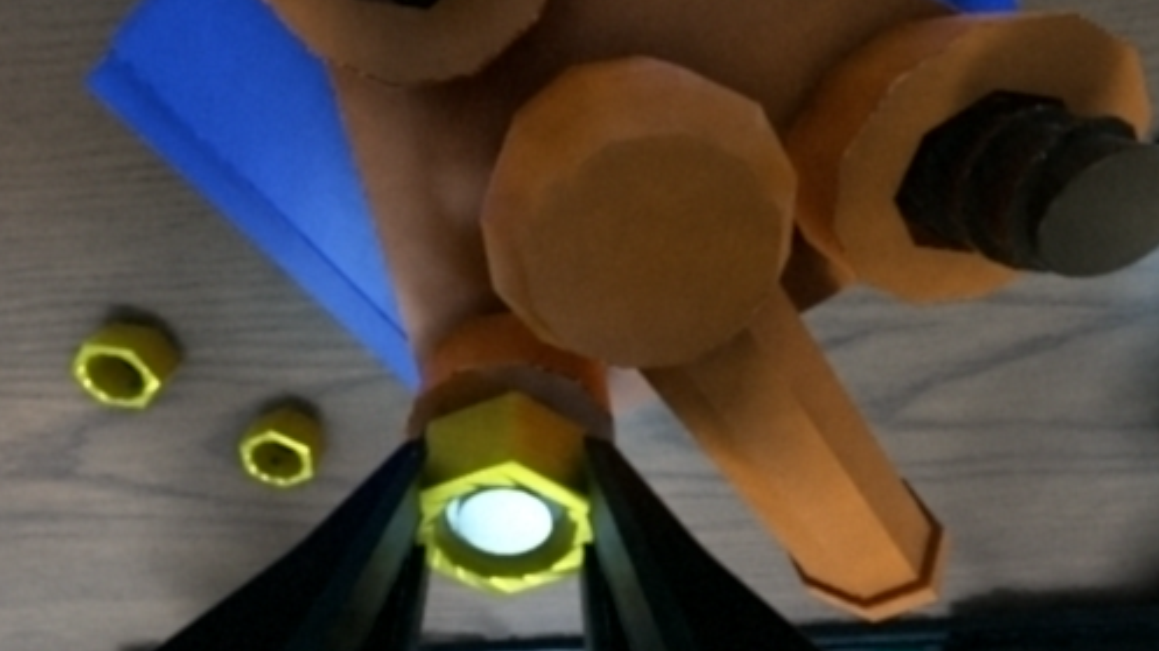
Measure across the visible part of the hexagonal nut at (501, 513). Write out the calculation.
Physical size: about 3.4 cm
Edges: (496, 399), (505, 592)
Apparent size = sqrt((505 - 496)^2 + (592 - 399)^2) = 193 px
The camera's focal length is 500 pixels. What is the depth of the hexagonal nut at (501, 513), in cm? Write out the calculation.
Distance = focal length * physical size / apparent size = 500 * 3.4 / 193 = 8.8 cm
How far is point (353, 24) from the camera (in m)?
0.066
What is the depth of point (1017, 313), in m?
0.201
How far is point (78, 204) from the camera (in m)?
0.184
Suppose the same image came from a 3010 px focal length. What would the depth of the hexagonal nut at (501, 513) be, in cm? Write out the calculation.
Distance = focal length * physical size / apparent size = 3010 * 3.4 / 193 = 53.0 cm
